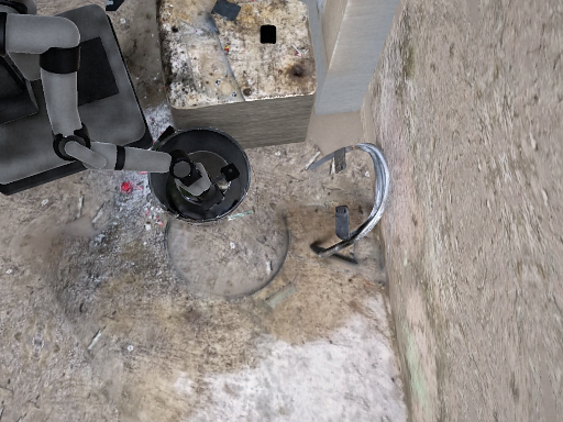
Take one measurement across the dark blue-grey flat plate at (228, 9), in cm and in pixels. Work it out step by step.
Physical span ≈ 7.2 cm
Edge pixels: (214, 5), (238, 13)
Apparent span = √((238 - 214)² + (13 - 5)²) = 25 px
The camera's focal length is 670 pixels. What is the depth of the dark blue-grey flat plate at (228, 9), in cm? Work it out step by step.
Distance from the camera = focal length × physical span / apparent span = 670 × 7.2 / 25 = 193.0 cm
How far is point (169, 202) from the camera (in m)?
2.066
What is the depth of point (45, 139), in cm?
197.8
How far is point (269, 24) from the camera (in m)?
1.883
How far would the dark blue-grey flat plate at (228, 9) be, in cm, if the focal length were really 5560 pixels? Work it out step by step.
Distance from the camera = focal length × physical span / apparent span = 5560 × 7.2 / 25 = 1601.3 cm
